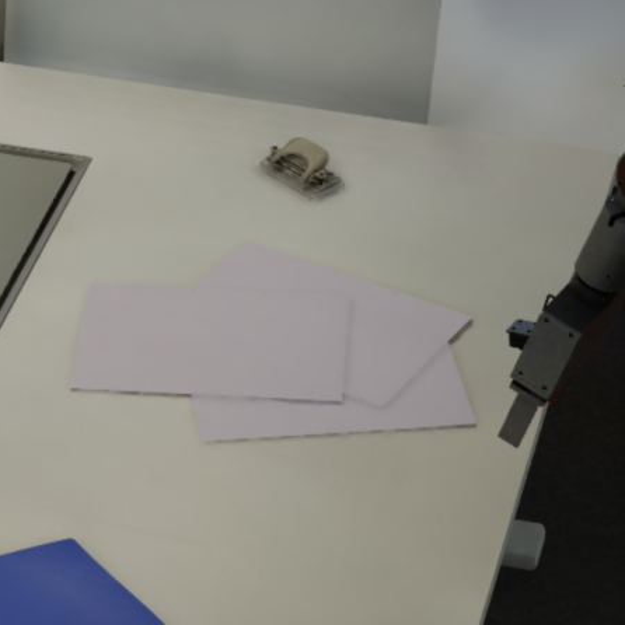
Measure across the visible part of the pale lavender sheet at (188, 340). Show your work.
True size: about 29.7 cm
Edges: (78, 335), (346, 348)
Size in the image = sqrt((346 - 78)^2 + (348 - 335)^2) = 268 px
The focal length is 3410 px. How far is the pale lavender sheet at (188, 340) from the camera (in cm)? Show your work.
Distance from the camera = focal length * true size / size in the image = 3410 * 29.7 / 268 = 377.9 cm
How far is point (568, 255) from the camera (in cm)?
394.6
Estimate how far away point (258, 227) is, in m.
3.986
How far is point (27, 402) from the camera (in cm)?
368.1
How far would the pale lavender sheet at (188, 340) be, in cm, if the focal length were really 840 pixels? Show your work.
Distance from the camera = focal length * true size / size in the image = 840 * 29.7 / 268 = 93.1 cm
